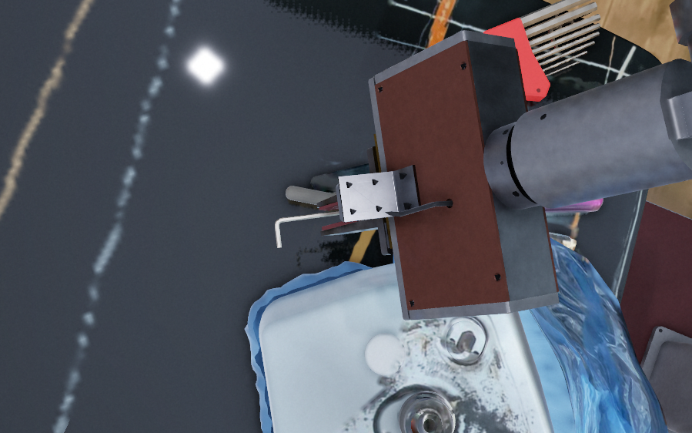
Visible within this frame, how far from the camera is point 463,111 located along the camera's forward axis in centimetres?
37.4

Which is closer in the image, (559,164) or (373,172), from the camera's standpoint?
(559,164)

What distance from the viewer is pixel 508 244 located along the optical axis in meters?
0.364

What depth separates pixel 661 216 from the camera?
124.3 centimetres

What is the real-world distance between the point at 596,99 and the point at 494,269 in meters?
0.100

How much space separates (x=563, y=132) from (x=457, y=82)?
2.99 inches

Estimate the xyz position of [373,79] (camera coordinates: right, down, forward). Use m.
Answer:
(0.017, -0.085, 0.431)

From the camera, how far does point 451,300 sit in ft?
1.272

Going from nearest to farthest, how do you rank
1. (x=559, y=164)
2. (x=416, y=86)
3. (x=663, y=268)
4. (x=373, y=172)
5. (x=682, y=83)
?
(x=682, y=83)
(x=559, y=164)
(x=416, y=86)
(x=373, y=172)
(x=663, y=268)

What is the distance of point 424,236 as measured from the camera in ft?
1.320

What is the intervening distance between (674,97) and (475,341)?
26.7 centimetres

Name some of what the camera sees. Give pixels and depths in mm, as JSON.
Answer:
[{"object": "silver hex key", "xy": [277, 226], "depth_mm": 511}]

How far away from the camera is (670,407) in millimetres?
1102

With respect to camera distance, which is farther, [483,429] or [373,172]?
[483,429]

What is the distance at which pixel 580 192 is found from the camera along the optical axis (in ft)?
1.080

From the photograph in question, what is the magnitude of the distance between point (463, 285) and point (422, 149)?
8.2 cm

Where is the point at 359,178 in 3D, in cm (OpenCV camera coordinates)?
(0.8, -2.3, 41.2)

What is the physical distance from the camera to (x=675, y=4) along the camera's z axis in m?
0.275
